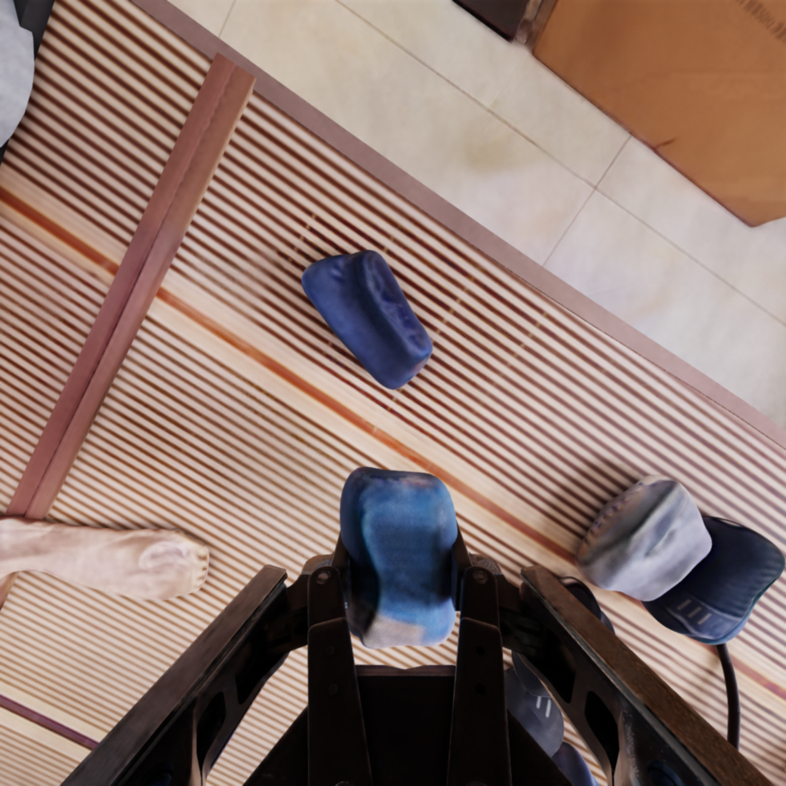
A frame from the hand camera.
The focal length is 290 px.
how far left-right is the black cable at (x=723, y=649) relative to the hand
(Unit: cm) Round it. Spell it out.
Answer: Right by twenty-six centimetres.
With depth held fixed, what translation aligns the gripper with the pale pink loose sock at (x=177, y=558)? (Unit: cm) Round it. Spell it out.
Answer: Left by seventeen centimetres, down by seven centimetres.
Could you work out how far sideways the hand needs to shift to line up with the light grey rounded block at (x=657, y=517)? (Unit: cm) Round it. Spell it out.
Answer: Right by seventeen centimetres.
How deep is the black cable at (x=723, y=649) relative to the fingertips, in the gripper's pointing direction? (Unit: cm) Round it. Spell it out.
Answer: Five centimetres.
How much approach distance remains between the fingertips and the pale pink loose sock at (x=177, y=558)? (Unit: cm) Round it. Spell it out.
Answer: Five centimetres.
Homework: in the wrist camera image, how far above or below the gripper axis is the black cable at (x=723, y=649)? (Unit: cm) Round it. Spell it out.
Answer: Down by fifteen centimetres.
